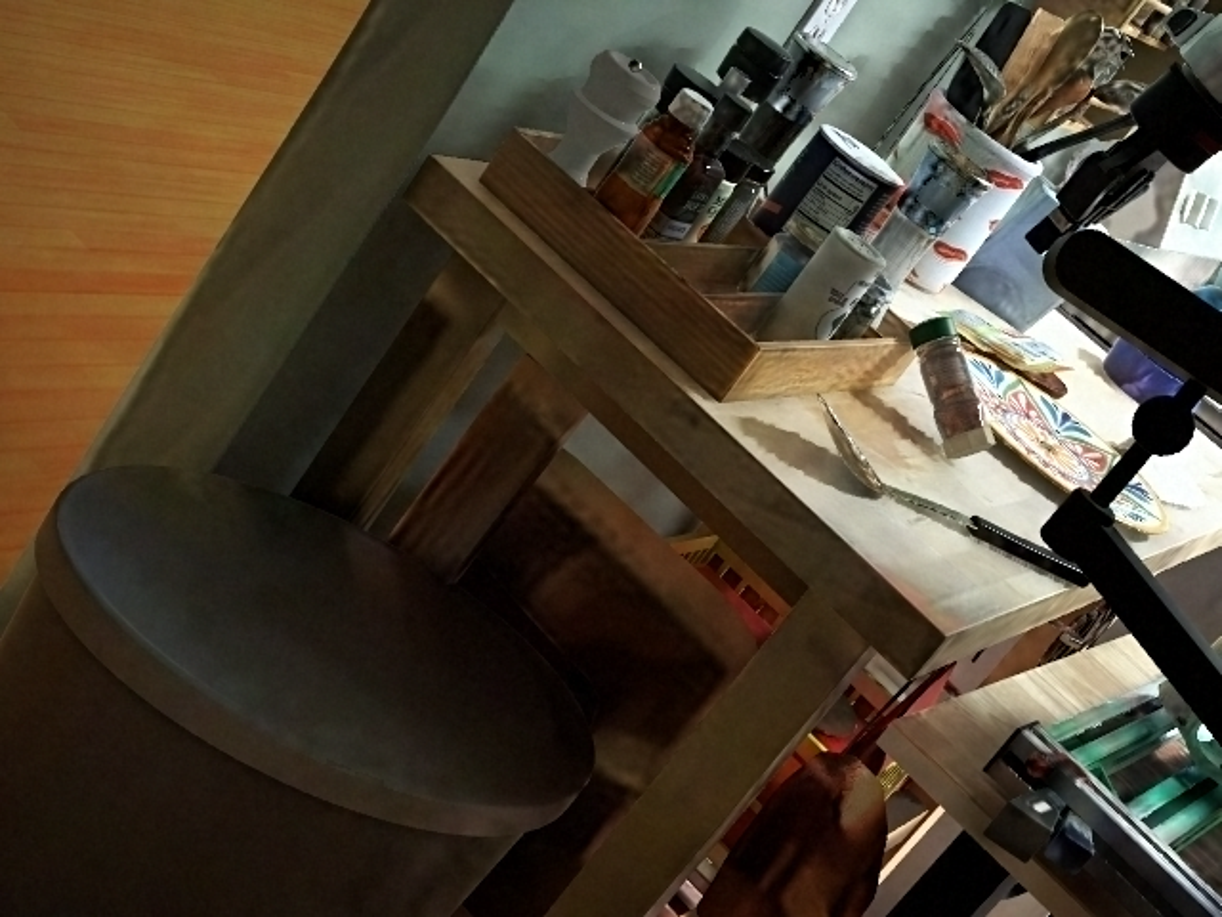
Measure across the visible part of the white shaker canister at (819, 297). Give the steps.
Real span ≈ 4.9 cm
Edges: (796, 280), (845, 317)
Span in the image = √((845 - 796)² + (317 - 280)²) = 61 px
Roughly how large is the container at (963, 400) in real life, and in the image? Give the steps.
Real span ≈ 10.1 cm
Edges: (934, 340), (972, 454)
Span in the image = √((972 - 934)² + (454 - 340)²) = 120 px
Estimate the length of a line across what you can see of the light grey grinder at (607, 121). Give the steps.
Real span ≈ 5.7 cm
Edges: (569, 95), (631, 138)
Span in the image = √((631 - 569)² + (138 - 95)²) = 75 px
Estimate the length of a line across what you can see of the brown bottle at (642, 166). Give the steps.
Real span ≈ 4.3 cm
Edges: (624, 153), (671, 187)
Span in the image = √((671 - 624)² + (187 - 153)²) = 58 px
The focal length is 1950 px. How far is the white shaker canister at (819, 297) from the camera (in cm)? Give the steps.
Depth = focal length × real span / span in the image = 1950 × 4.9 / 61 = 156.6 cm
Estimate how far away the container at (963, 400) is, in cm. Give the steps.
Depth = focal length × real span / span in the image = 1950 × 10.1 / 120 = 164.1 cm
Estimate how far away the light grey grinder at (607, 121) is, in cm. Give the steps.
Depth = focal length × real span / span in the image = 1950 × 5.7 / 75 = 148.2 cm
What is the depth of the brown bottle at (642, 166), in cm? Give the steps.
Depth = focal length × real span / span in the image = 1950 × 4.3 / 58 = 144.6 cm
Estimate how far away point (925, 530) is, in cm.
146.1
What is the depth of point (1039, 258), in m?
2.202
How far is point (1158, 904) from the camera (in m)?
1.266
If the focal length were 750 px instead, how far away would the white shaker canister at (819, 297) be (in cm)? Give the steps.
Depth = focal length × real span / span in the image = 750 × 4.9 / 61 = 60.2 cm
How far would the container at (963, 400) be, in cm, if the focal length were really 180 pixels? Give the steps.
Depth = focal length × real span / span in the image = 180 × 10.1 / 120 = 15.2 cm
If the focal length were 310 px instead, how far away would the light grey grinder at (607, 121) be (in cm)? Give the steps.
Depth = focal length × real span / span in the image = 310 × 5.7 / 75 = 23.6 cm
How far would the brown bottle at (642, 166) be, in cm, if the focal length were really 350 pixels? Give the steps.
Depth = focal length × real span / span in the image = 350 × 4.3 / 58 = 25.9 cm
